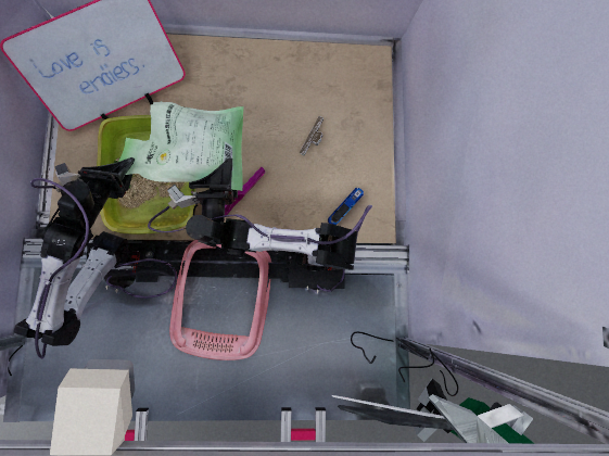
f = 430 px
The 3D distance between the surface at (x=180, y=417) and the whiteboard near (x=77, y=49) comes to 1.12 meters.
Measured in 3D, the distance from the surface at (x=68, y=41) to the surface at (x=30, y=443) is 1.18 meters.
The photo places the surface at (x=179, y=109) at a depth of 1.12 meters.
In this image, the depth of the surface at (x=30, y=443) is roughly 0.39 meters.
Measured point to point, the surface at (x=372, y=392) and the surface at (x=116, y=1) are 1.38 meters apart.
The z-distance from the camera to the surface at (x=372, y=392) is 1.36 meters.
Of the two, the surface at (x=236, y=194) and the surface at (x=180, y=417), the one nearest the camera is the surface at (x=236, y=194).
